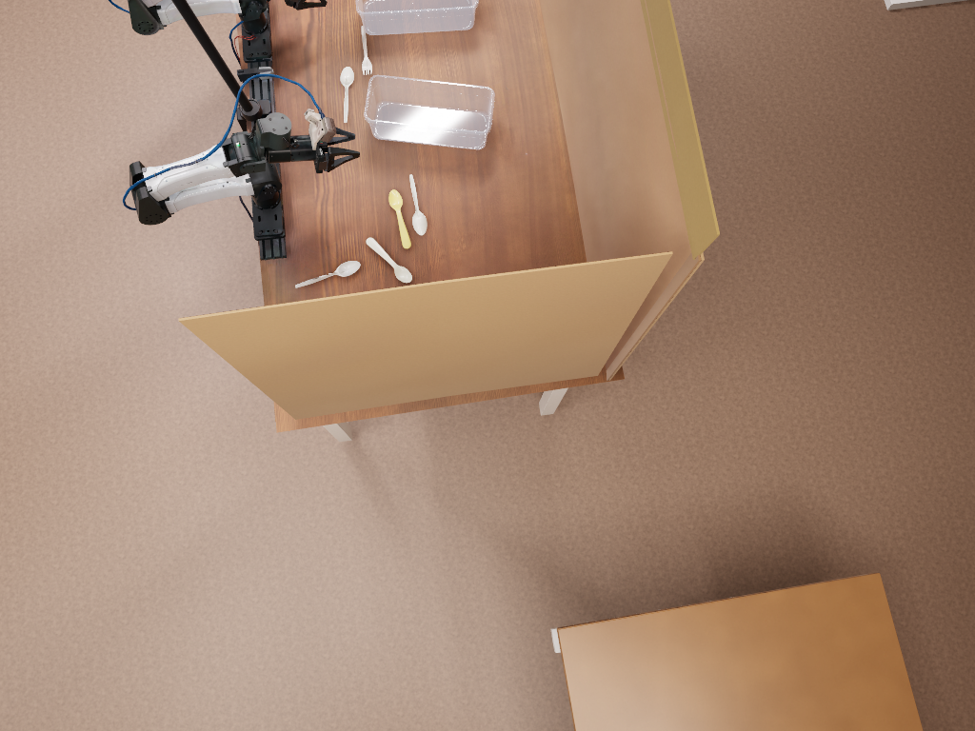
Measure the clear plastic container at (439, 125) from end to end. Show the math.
Real span: about 32.9 cm
Endpoints: (365, 105), (492, 119)
Span in pixels = sqrt((492 - 365)^2 + (119 - 105)^2) = 128 px
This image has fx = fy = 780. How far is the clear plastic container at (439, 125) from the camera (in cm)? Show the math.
Depth = focal length * real span / span in pixels = 780 * 32.9 / 128 = 200.5 cm
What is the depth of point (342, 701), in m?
2.38
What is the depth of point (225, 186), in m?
1.79
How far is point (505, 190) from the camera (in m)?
2.00
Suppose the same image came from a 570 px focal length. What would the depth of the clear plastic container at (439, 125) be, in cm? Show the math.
Depth = focal length * real span / span in pixels = 570 * 32.9 / 128 = 146.5 cm
